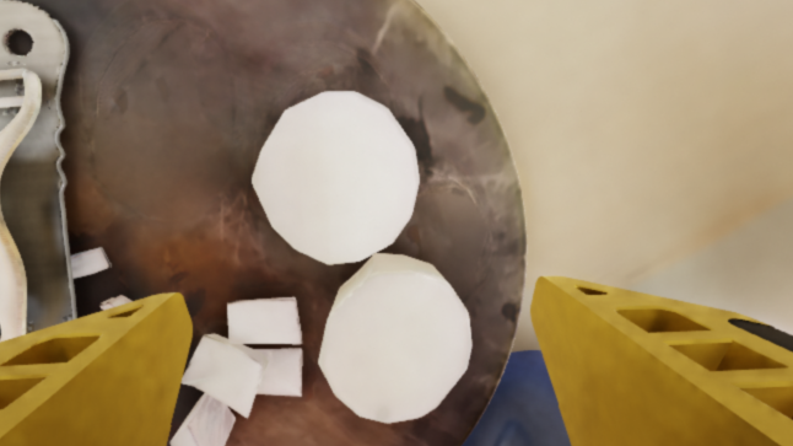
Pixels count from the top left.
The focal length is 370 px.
**Question:** How far is the white radish chunk seen at (204, 371) from the end effector fingertips?
1) 212 mm
2) 59 mm
3) 112 mm
**Answer:** 3

**Question:** How far is the spot at pixel (241, 179) from the end effector fingertips?
1) 260 mm
2) 411 mm
3) 165 mm
4) 104 mm
**Answer:** 4

**Question:** How far is the spot at pixel (55, 210) from the end effector fingertips?
1) 1054 mm
2) 157 mm
3) 296 mm
4) 558 mm
**Answer:** 2

**Question:** How far is the spot at pixel (340, 135) from the end effector fingertips?
1) 112 mm
2) 64 mm
3) 37 mm
4) 21 mm
**Answer:** 2

